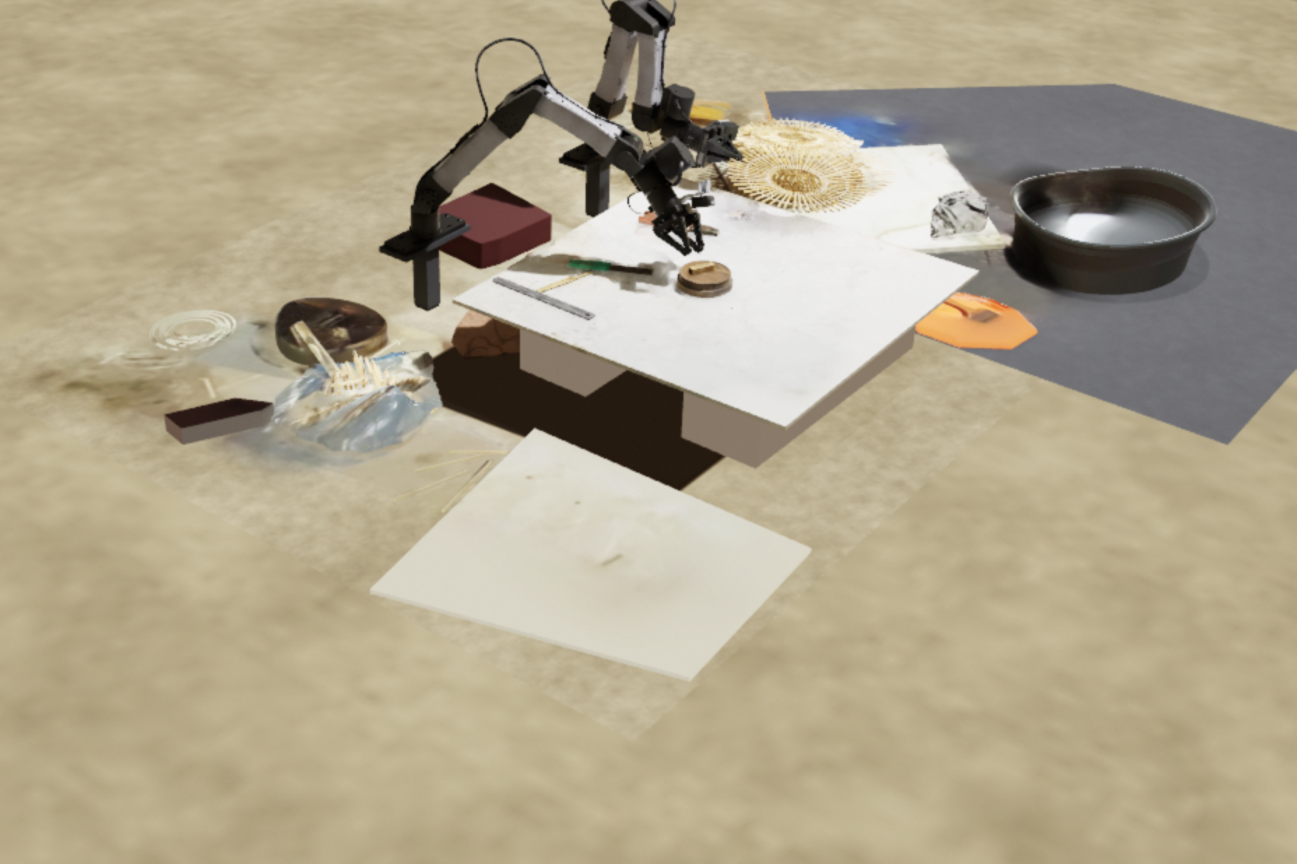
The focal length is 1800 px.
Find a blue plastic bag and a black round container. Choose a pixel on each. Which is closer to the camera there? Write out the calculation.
Blue plastic bag: pixel (348, 420), depth ~ 355.0 cm
Black round container: pixel (1085, 239), depth ~ 427.7 cm
Comparison: 355.0 < 427.7
Closer: blue plastic bag
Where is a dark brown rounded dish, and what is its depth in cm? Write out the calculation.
Position in the image: (343, 327)
Opposite edges: (275, 332), (387, 332)
Size in the image = 387 - 275 = 112 px
Actual size ~ 23.7 cm
Depth = focal length * actual size / size in the image = 1800 * 23.7 / 112 = 380.9 cm
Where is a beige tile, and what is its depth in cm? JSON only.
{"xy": [619, 566], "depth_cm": 320.5}
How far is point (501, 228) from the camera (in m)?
4.22
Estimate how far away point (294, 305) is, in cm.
391.5
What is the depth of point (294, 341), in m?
3.81
